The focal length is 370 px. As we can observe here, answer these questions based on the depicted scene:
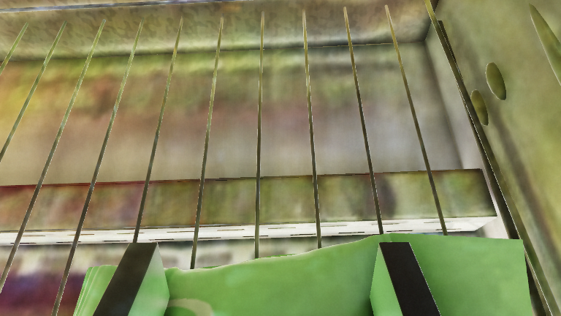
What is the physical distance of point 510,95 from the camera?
0.417 ft

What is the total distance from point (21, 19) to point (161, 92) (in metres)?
0.08

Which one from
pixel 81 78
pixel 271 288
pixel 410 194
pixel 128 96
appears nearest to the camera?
pixel 271 288

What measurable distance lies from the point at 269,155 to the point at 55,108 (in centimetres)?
11.9

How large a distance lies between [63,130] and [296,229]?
0.431 feet

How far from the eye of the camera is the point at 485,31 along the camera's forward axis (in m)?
0.14

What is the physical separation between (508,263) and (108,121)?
180 millimetres

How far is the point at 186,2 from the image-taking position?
0.607ft

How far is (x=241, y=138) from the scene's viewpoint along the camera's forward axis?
18.1cm

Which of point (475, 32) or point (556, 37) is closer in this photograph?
point (556, 37)

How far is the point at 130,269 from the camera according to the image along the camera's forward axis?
0.259 ft

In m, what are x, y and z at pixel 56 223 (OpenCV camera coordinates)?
(-0.084, 0.025, 0.141)

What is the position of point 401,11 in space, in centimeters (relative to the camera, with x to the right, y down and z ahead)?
(6.2, -7.5, 19.2)

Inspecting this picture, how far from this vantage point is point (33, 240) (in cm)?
15.0

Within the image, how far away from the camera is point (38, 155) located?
182mm

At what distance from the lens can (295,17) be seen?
0.639ft

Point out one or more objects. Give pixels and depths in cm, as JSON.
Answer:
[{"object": "oven rack", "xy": [552, 308], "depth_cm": 10.1}]

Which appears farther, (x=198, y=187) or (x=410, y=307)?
(x=198, y=187)
